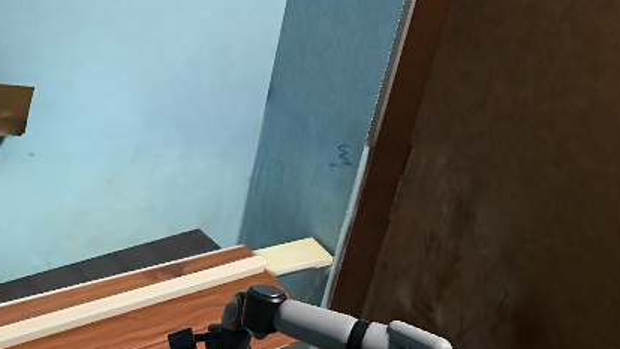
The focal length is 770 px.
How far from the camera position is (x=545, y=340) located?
157.2 centimetres

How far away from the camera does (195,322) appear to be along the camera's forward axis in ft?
5.355

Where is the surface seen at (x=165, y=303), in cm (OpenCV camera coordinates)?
(-30.6, 27.3, 165.4)

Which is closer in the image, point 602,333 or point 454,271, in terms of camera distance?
point 602,333

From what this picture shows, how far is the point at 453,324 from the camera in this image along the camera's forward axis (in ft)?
5.861

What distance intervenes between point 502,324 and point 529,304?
93 mm

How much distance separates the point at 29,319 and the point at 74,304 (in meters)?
0.109

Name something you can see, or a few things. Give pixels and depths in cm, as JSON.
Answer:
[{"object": "wide cream board", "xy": [297, 258], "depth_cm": 190.9}]

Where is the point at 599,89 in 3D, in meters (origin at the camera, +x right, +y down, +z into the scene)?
(0.530, -0.156, 1.404)

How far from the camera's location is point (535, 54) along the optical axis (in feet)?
4.961

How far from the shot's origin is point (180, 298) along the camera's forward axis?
5.502 feet

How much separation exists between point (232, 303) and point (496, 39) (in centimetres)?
78.2

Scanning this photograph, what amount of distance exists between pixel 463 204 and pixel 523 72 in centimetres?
33.4

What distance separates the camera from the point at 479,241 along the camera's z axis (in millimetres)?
1689

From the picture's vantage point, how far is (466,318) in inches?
68.85

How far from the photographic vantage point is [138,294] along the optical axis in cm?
162.1
